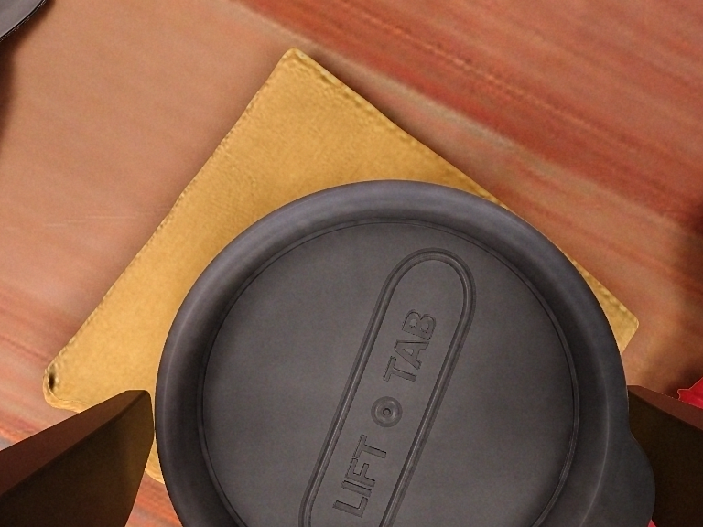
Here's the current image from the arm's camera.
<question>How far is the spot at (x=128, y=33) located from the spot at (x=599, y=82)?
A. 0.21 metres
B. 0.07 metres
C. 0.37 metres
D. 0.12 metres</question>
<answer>D.</answer>
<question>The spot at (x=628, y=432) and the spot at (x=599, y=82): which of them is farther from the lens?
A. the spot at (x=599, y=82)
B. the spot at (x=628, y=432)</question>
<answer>A.</answer>
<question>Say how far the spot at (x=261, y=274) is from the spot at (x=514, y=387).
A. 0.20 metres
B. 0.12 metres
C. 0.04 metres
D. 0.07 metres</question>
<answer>C.</answer>
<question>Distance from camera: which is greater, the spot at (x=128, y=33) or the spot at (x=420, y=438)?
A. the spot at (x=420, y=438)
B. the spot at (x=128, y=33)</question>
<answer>B.</answer>
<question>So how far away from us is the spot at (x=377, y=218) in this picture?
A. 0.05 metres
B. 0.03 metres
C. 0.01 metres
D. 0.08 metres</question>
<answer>D.</answer>
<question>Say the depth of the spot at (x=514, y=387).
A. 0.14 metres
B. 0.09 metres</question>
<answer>B.</answer>
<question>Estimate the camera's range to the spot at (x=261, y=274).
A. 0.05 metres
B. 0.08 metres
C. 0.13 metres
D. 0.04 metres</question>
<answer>B.</answer>
